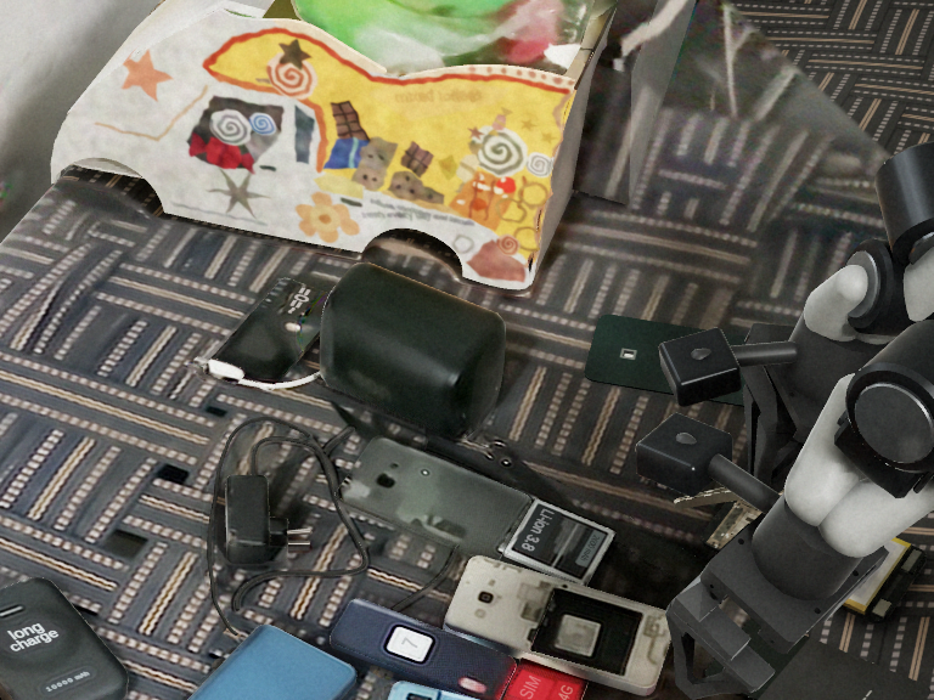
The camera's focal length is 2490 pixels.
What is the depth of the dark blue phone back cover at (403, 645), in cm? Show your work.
Real size ≈ 11.7 cm
Endpoints: (339, 620), (507, 685)
Size in the image = √((507 - 339)² + (685 - 620)²) = 180 px
Depth = focal length · real size / size in the image = 2490 · 11.7 / 180 = 161.8 cm
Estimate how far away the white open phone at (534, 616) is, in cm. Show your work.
Real size ≈ 14.4 cm
Endpoints: (455, 593), (664, 656)
Size in the image = √((664 - 455)² + (656 - 593)²) = 218 px
Depth = focal length · real size / size in the image = 2490 · 14.4 / 218 = 164.5 cm
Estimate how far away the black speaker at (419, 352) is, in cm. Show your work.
Real size ≈ 13.6 cm
Endpoints: (322, 314), (500, 385)
Size in the image = √((500 - 322)² + (385 - 314)²) = 192 px
Depth = focal length · real size / size in the image = 2490 · 13.6 / 192 = 176.4 cm
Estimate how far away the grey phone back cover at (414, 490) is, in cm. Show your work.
Real size ≈ 12.2 cm
Endpoints: (353, 465), (515, 532)
Size in the image = √((515 - 353)² + (532 - 465)²) = 175 px
Depth = focal length · real size / size in the image = 2490 · 12.2 / 175 = 173.6 cm
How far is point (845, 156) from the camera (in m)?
1.975
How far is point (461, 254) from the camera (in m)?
1.848
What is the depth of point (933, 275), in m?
1.466
